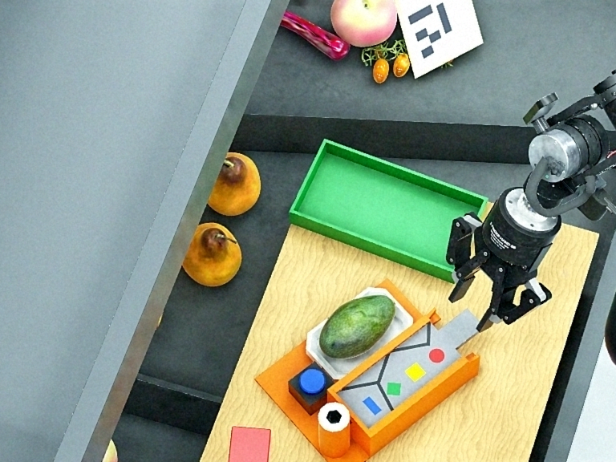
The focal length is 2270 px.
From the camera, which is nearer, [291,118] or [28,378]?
[28,378]

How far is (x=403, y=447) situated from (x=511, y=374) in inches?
6.10

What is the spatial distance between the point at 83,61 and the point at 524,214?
50.2 cm

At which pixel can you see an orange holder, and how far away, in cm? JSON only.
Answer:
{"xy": [306, 403], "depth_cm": 257.6}

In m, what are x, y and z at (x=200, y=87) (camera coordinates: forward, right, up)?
(2.281, -0.108, 0.145)

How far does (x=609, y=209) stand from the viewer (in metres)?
2.460

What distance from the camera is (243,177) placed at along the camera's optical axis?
2760mm

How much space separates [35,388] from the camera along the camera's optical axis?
2131 millimetres

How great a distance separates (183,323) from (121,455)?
0.184m

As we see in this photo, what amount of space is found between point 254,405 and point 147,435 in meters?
0.159

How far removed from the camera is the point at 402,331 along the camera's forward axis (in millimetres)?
2635

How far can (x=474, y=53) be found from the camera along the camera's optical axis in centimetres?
292.5

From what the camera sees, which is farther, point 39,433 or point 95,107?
point 95,107

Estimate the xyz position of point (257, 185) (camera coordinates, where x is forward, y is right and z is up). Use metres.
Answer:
(2.795, -0.062, 0.056)

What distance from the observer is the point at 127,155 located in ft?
7.368

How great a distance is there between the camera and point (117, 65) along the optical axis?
2294 mm

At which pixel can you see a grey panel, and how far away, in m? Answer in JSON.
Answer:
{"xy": [376, 395], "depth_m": 2.550}

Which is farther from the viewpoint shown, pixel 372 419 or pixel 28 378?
pixel 372 419

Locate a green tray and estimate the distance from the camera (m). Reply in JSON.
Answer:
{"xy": [362, 199], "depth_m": 2.723}

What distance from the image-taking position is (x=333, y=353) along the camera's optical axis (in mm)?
2590
